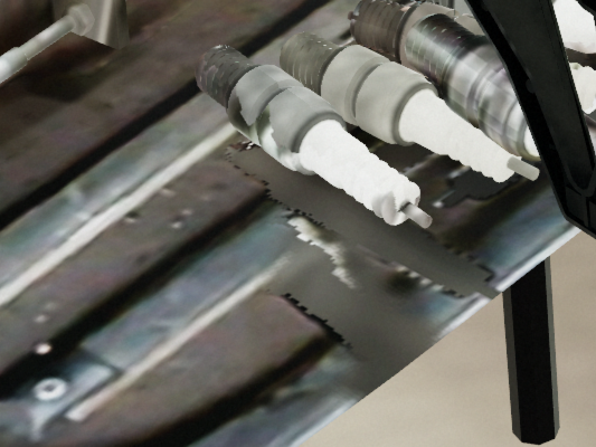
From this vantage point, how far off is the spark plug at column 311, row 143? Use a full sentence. The spark plug at column 311, row 143 is at a depth of 47.5 centimetres.
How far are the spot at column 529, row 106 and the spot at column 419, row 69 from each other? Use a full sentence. The straight-line distance between the spot at column 529, row 106 and the spot at column 419, row 69 is 4.8 centimetres.
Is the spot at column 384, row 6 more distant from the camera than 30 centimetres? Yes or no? Yes.
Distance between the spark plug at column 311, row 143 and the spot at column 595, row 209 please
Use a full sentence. Measured in 3D, the distance from the spark plug at column 311, row 143 to the spot at column 595, row 209 is 10.2 centimetres.
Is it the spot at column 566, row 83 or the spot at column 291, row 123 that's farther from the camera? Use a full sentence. Comparing the spot at column 566, row 83 with the spot at column 291, row 123, the object at greater depth is the spot at column 291, row 123.
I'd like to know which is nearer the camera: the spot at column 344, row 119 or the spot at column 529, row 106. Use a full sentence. Weighing the spot at column 344, row 119 against the spot at column 529, row 106 for camera distance, the nearer is the spot at column 529, row 106.
